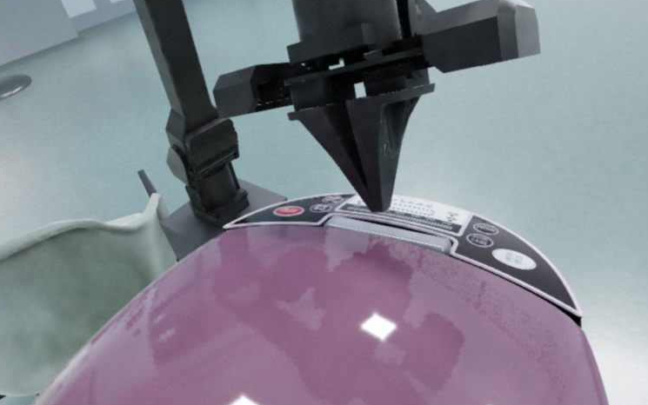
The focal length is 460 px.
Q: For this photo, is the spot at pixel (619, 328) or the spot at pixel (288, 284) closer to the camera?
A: the spot at pixel (288, 284)
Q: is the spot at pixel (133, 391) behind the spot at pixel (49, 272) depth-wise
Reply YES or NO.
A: NO
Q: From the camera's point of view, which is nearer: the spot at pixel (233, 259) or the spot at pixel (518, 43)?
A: the spot at pixel (518, 43)
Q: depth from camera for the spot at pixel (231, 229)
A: 31.6cm
